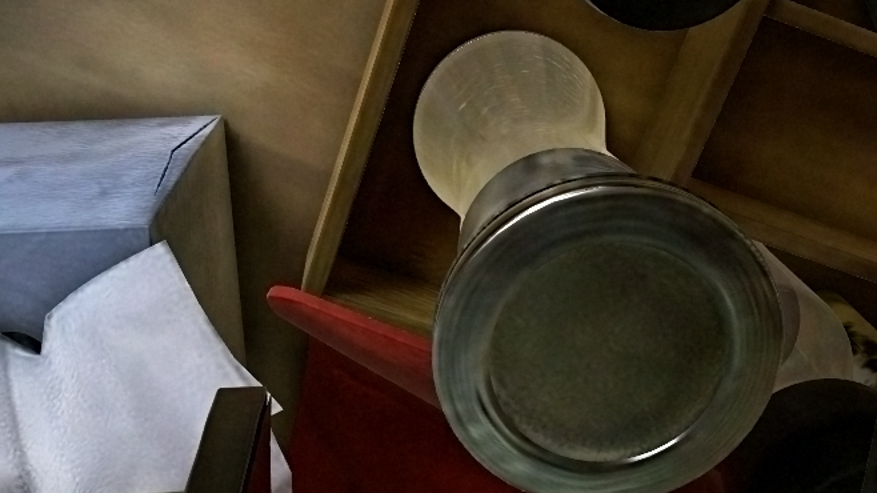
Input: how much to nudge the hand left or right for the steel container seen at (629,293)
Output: 1.7 centimetres to the right
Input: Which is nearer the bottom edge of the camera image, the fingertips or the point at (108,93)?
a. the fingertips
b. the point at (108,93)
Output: a
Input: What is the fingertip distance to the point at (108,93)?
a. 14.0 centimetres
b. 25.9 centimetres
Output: b
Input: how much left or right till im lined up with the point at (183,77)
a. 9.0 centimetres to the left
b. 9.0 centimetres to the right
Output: a
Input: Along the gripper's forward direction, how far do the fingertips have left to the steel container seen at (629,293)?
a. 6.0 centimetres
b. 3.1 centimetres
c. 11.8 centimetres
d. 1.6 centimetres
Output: b
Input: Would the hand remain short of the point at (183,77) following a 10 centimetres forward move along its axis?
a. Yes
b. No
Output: a
